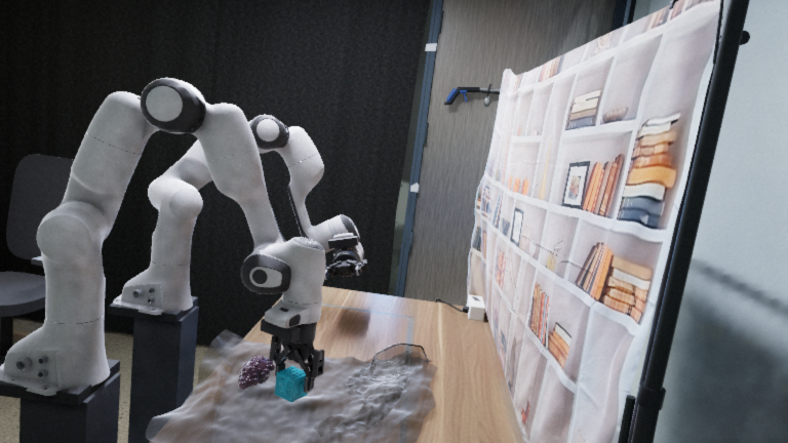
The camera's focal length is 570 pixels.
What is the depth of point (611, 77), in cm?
106.6
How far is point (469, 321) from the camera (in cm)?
199.1
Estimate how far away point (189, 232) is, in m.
1.67
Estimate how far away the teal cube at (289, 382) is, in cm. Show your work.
Real span ≈ 8.1 cm
Opposite edges: (288, 367), (292, 401)
Span in the image = √((292 − 288)² + (401 − 367)²) = 34 px
Depth = focal length × real span ÷ span in the image = 570 × 8.1 ÷ 34 = 135.8 cm
